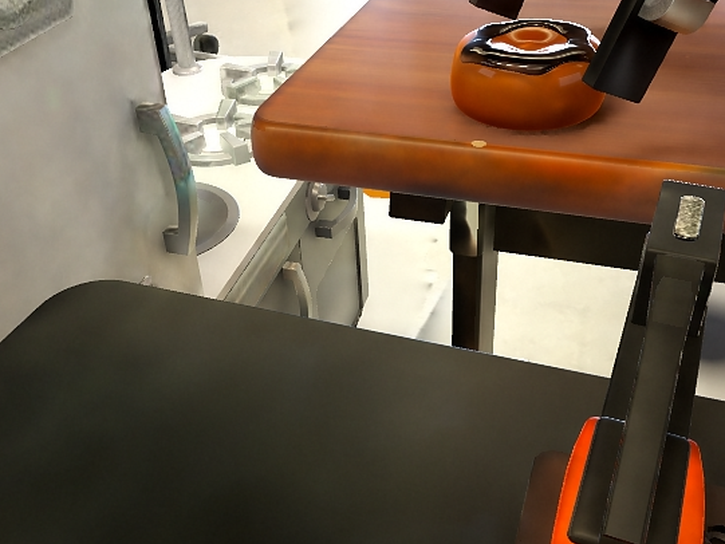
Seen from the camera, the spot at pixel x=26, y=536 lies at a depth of 7.1 in.
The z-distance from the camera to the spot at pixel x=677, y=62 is 13.8 in.
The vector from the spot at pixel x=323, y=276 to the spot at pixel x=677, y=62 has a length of 29.8 in.
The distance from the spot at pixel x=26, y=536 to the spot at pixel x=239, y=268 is 23.0 in.
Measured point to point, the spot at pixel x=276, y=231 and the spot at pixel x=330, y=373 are 25.8 in apart.
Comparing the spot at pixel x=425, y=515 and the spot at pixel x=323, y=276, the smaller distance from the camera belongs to the spot at pixel x=425, y=515.
